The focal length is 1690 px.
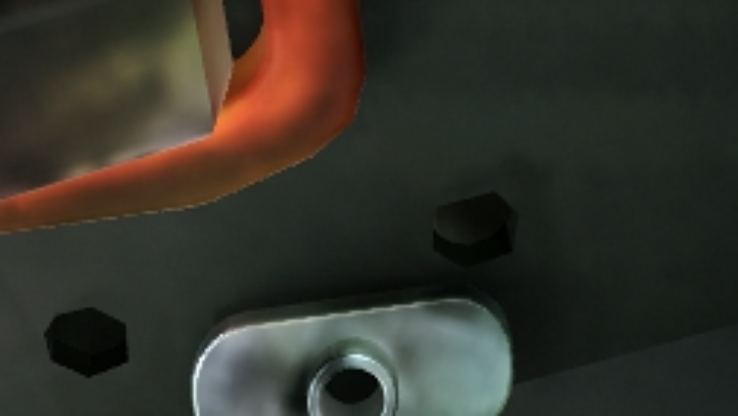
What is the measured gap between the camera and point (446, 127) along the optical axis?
0.324 ft

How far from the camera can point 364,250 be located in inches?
4.07

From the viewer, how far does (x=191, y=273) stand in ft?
0.340

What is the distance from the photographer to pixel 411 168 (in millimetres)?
100

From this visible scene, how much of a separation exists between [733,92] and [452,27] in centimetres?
1.7

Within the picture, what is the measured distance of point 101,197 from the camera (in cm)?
9.4

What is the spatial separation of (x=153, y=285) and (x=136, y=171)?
0.041 feet

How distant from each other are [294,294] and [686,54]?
0.028 metres

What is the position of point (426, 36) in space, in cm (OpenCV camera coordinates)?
(0.3, -1.0, 9.6)

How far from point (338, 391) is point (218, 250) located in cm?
1.3

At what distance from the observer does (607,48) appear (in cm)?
9.7

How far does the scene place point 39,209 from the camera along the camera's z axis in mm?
94

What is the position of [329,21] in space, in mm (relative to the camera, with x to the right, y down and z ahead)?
(-2, -10, 89)

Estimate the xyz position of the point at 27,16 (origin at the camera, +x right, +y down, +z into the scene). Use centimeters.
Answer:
(-1.6, -0.9, 8.0)

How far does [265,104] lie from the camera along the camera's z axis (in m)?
0.092

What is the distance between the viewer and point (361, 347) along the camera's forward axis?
0.337 ft
